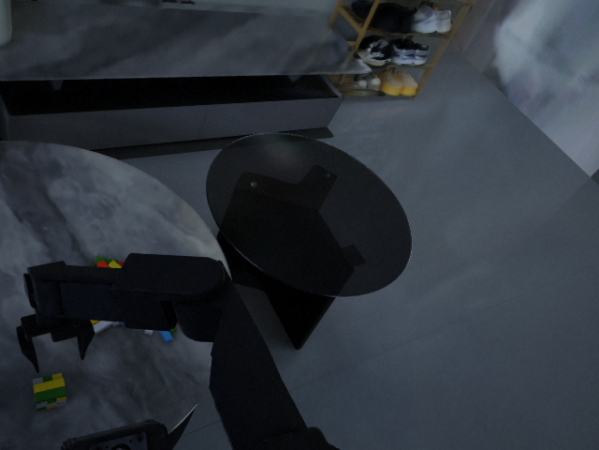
The distance from the camera to the green block at (44, 395) is 994 millimeters.
The camera is separated from pixel (8, 296) by 1137 millimeters.
The green block at (44, 395) and pixel (107, 331) sit about 195 millimeters from each other.
A straight line from pixel (67, 180) to pixel (69, 161) would be 70 millimeters long.
The depth of pixel (131, 339) is 1168 millimeters.
Of pixel (69, 161) and pixel (107, 331), the one sitting further away is pixel (69, 161).
